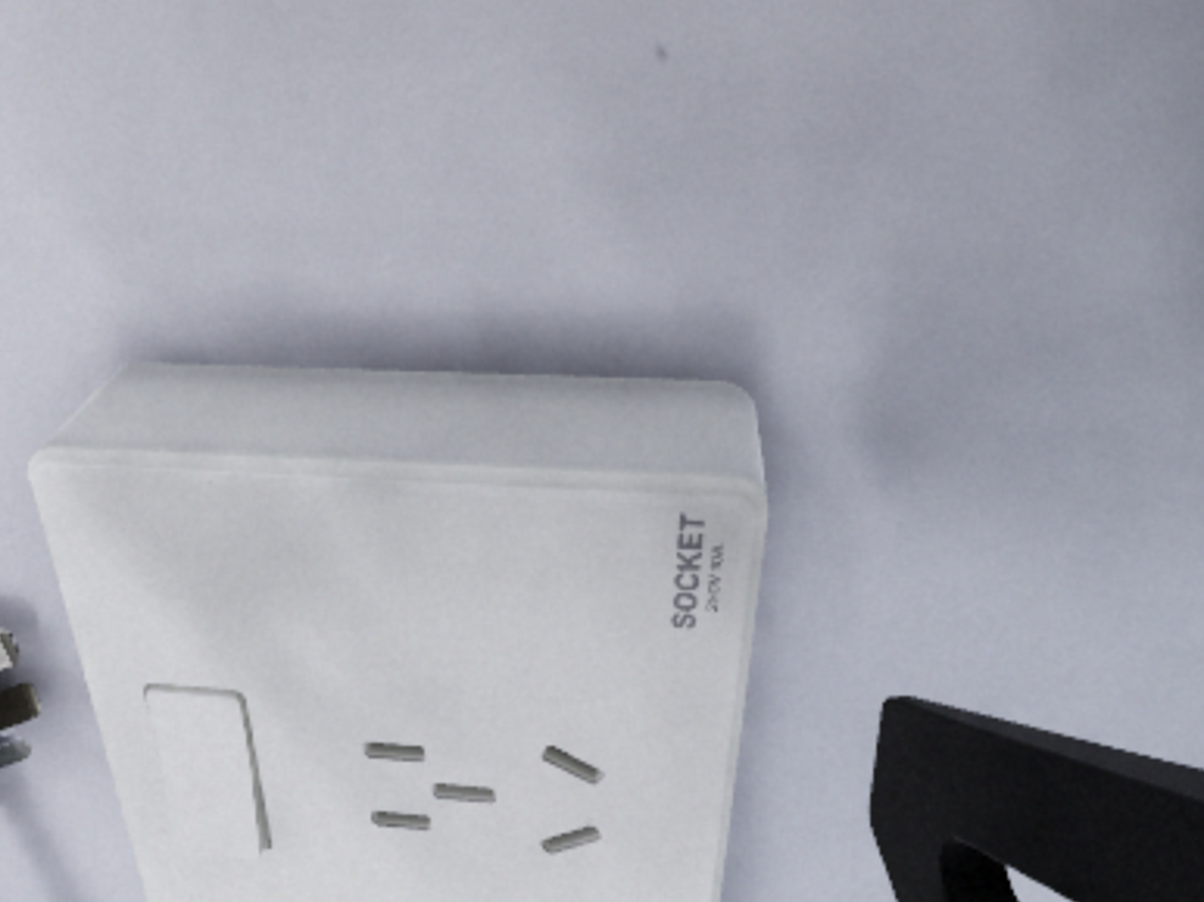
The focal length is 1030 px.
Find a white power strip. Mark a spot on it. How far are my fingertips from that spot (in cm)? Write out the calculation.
Where the fingertips would meet: pixel (430, 754), depth ≈ 10.3 cm
White power strip: pixel (463, 806), depth ≈ 13.7 cm
Forward = object depth − fingertip depth = 13.7 − 10.3 = 3.4 cm
Right of the fingertips ≈ 0.3 cm
Down from the fingertips ≈ 1.7 cm
Distance = √(forward² + right² + down²) = √(3.4² + 0.3² + 1.7²) = 3.8 cm
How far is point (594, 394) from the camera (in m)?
0.13
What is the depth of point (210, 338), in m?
0.14
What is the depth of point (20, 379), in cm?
14.5
